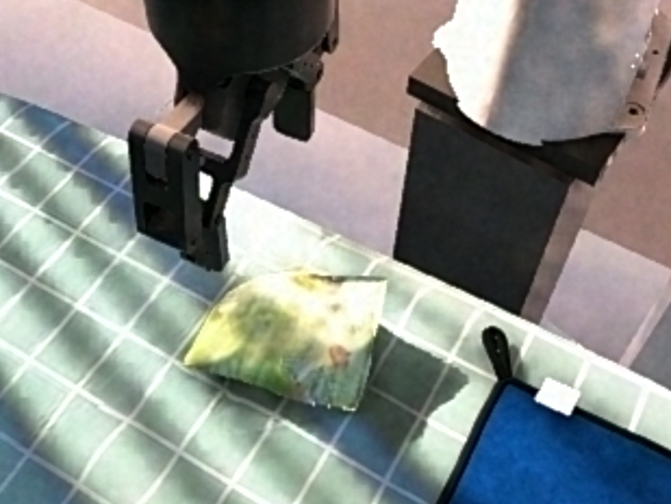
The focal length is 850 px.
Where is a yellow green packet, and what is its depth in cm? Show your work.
Position in the image: (320, 333)
Opposite edges: (210, 313), (373, 346)
Size in the image = sqrt((373 - 210)**2 + (346 - 313)**2) = 166 px
Actual size ~ 10.8 cm
Distance = focal length * actual size / size in the image = 850 * 10.8 / 166 = 55.3 cm
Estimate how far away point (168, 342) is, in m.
0.56
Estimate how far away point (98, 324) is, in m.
0.57
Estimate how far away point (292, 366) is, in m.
0.53
